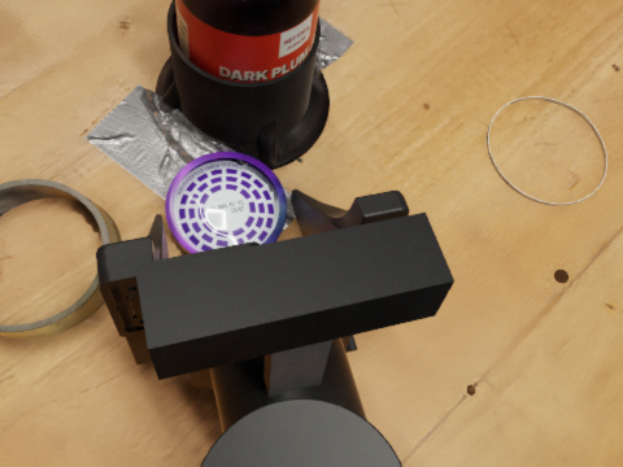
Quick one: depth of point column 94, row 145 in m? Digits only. 0.388
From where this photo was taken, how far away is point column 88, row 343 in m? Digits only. 0.343
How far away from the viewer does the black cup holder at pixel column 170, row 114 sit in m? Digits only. 0.395
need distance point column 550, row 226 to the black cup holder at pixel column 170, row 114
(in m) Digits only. 0.237
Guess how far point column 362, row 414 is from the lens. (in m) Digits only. 0.261
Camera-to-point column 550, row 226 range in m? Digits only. 0.403
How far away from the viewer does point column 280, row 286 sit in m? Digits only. 0.193
